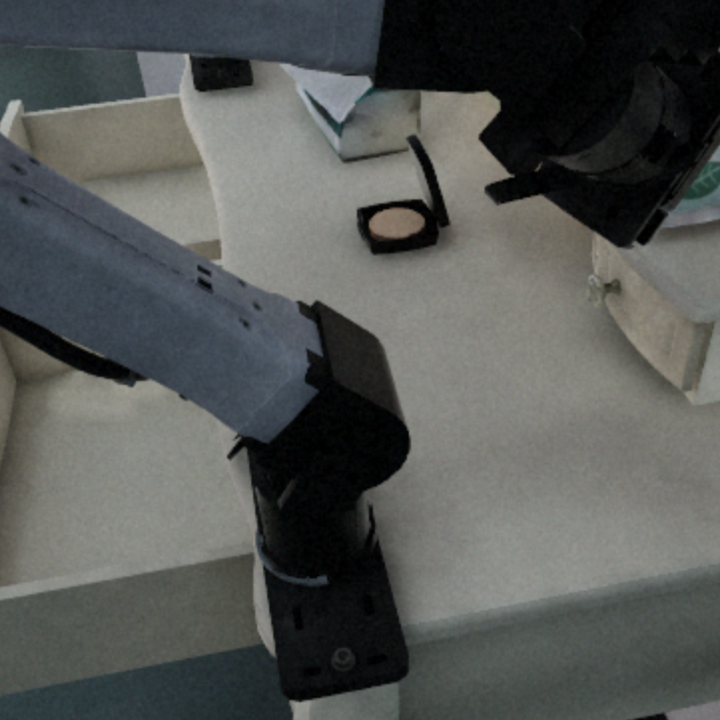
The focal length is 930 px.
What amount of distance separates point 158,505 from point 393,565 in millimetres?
306

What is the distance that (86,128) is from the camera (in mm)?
1203

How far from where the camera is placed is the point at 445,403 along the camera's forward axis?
0.658 meters

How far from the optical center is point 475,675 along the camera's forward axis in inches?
23.80

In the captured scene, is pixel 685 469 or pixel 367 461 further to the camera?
pixel 685 469

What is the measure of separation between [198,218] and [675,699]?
0.775 m

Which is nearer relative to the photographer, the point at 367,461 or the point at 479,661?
the point at 367,461

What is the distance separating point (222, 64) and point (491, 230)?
46.5 cm

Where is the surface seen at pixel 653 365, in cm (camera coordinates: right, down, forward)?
(20.7, 0.5, 65.2)

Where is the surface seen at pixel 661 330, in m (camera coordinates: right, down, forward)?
(0.205, -0.020, 0.628)

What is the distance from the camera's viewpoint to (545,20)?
337 mm

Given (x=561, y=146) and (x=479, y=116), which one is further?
(x=479, y=116)

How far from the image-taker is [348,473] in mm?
467

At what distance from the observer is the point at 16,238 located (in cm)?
37.0

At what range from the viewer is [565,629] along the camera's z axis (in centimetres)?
59.1

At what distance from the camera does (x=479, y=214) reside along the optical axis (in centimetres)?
85.6

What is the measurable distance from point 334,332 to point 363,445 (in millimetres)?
60
